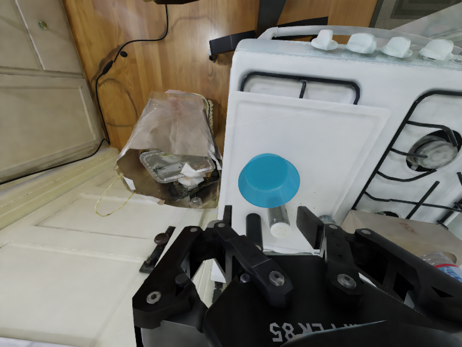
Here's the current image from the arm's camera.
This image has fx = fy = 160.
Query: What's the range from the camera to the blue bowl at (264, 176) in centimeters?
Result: 36.8 centimeters
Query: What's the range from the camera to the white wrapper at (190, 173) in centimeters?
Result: 59.4 centimeters
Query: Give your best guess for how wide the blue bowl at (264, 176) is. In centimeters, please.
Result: 11.9 centimeters
